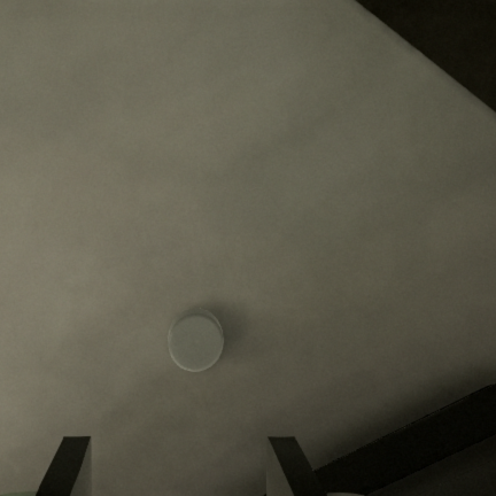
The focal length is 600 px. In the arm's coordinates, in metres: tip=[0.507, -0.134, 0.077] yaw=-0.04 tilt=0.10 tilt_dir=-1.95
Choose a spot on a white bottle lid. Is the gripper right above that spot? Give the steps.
White bottle lid: pixel (187, 346)
Going straight down, the gripper lands at: (178, 332)
Error right in the image ≈ 0.004 m
Error up in the image ≈ -0.007 m
Image right, in the arm's axes = (cos(yaw), sin(yaw)) = (cos(-0.04), sin(-0.04)) = (0.999, -0.040)
Image up, in the arm's axes = (-sin(yaw), cos(yaw)) = (0.040, 0.999)
Move = error right · image right + error up · image up = 0.004 · (0.999, -0.040) + (-0.007) · (0.040, 0.999) = (0.004, -0.007) m
Target = tip + move = (0.507, -0.134) + (0.004, -0.007) = (0.511, -0.141) m
Length of the move = √(0.004² + (-0.007)²) = 0.008 m
Lined up (within 0.02 m)? 0.008 < 0.02, so yes
